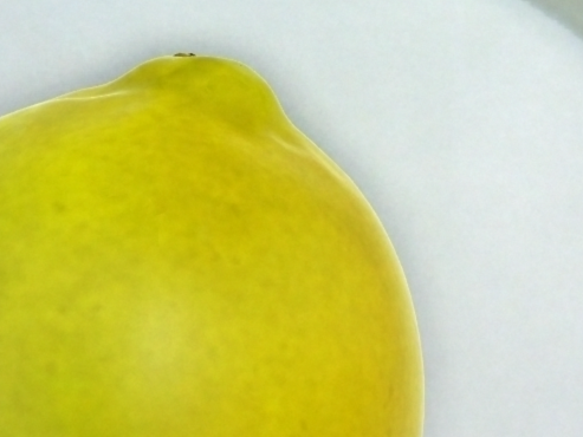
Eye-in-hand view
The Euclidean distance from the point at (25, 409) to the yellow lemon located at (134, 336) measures 1.1 cm.
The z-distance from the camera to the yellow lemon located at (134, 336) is 8.2 cm.
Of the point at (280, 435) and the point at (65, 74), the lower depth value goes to the point at (280, 435).
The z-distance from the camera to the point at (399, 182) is 14.0 cm.
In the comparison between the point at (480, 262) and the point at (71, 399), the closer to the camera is the point at (71, 399).
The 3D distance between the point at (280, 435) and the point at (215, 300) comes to 1.3 cm.
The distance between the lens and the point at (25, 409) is 8.1 cm.
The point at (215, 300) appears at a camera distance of 8.5 cm.
